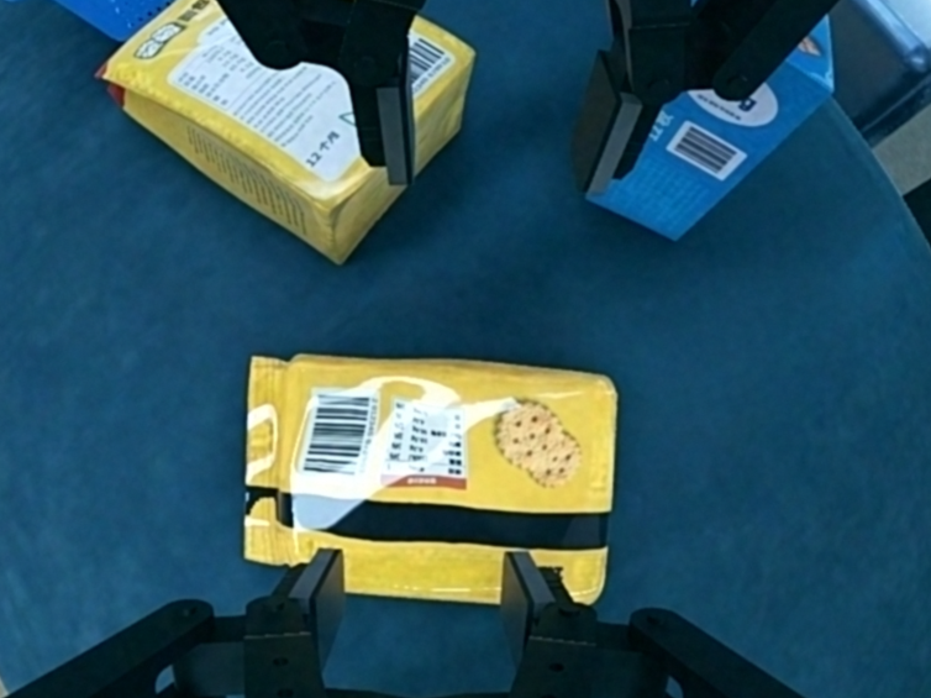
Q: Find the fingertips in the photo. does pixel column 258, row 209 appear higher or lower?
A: higher
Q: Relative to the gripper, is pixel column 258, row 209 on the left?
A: yes
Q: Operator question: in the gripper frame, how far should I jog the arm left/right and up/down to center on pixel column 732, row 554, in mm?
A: 158 mm right and 30 mm down
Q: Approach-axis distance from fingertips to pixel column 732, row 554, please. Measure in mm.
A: 85 mm
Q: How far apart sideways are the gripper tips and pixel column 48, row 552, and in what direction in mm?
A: 210 mm left
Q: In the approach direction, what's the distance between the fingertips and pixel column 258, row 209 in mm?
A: 113 mm
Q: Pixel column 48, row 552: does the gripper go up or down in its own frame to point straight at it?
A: down
